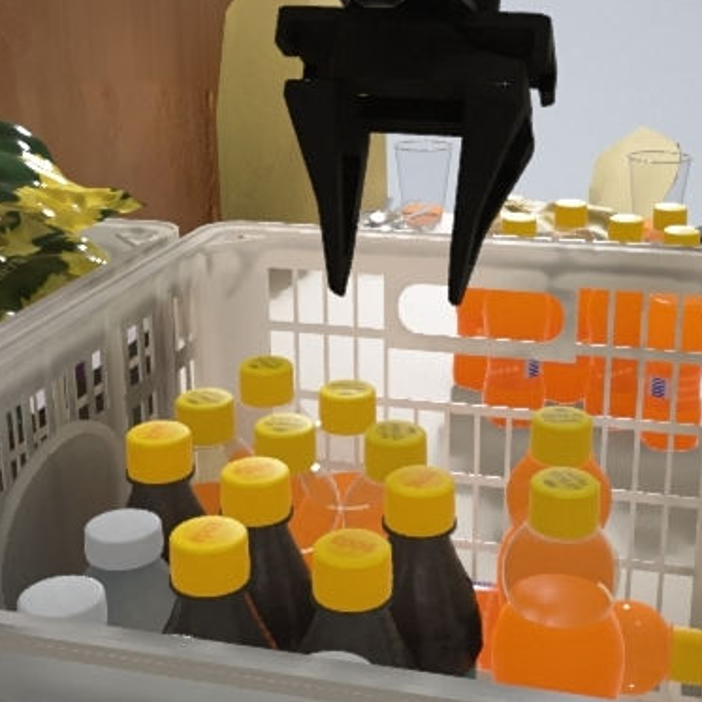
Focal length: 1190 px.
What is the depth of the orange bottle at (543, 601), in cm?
47.4
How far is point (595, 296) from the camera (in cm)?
96.7
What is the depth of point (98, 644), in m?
0.264
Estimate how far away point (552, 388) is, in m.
1.036
